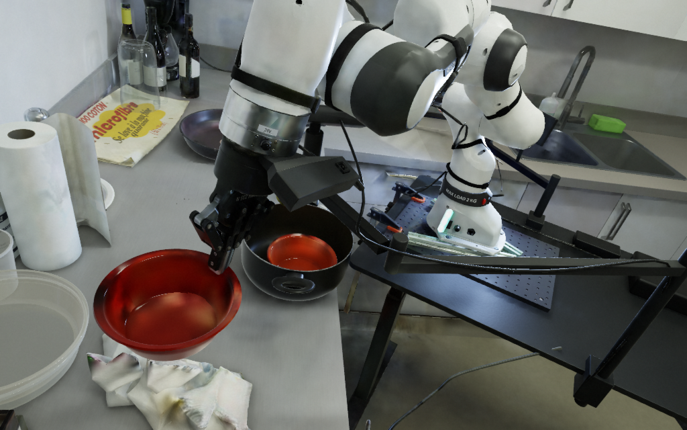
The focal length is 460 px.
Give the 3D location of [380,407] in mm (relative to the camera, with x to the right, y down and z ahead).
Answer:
(151, 779, 1869)

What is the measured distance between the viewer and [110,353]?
2.567 ft

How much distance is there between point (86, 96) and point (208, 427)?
1226 mm

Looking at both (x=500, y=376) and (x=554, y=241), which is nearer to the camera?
(x=554, y=241)

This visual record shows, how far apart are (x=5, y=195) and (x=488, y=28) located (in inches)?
35.67

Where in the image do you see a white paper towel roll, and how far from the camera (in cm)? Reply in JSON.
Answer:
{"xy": [50, 175], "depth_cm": 84.7}

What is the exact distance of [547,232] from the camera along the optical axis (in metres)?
1.458

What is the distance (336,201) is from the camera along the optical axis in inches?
28.99

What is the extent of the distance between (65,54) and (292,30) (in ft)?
4.126

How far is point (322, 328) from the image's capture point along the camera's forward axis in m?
0.943

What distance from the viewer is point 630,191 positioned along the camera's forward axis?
6.027ft

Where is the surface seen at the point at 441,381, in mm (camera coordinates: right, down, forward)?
(429, 730, 2028)

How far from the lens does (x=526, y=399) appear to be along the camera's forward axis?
2.028m

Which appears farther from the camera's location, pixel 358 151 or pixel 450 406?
pixel 450 406

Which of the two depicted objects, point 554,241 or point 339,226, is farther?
point 554,241

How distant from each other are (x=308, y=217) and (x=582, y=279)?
30.69 inches

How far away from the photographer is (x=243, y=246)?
0.977 meters

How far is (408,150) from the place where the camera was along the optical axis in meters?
1.725
